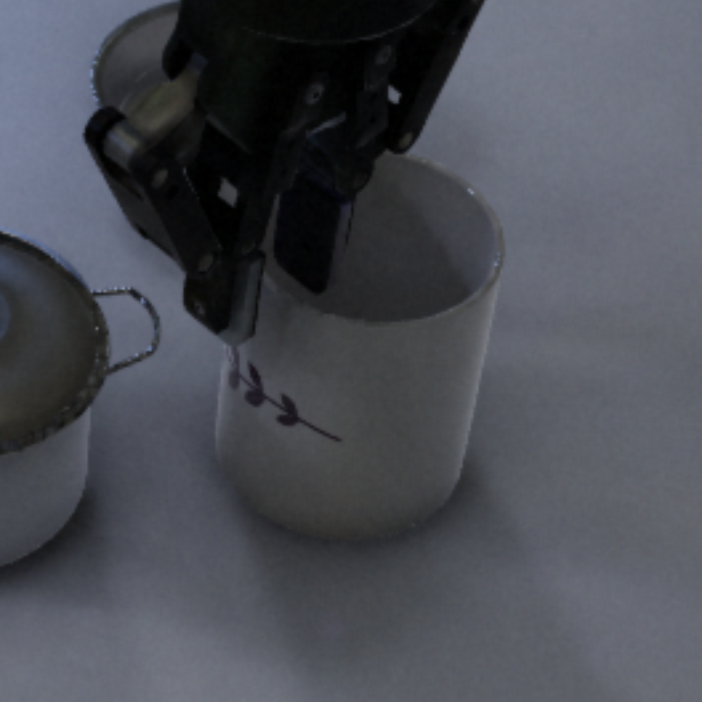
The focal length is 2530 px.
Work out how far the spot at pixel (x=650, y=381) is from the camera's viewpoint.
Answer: approx. 876 mm
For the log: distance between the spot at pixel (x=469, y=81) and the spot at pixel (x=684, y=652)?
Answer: approx. 278 mm
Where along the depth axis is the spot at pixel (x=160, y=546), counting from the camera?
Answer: approx. 800 mm
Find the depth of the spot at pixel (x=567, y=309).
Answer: approx. 897 mm
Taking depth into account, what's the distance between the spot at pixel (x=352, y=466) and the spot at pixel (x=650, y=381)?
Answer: approx. 140 mm
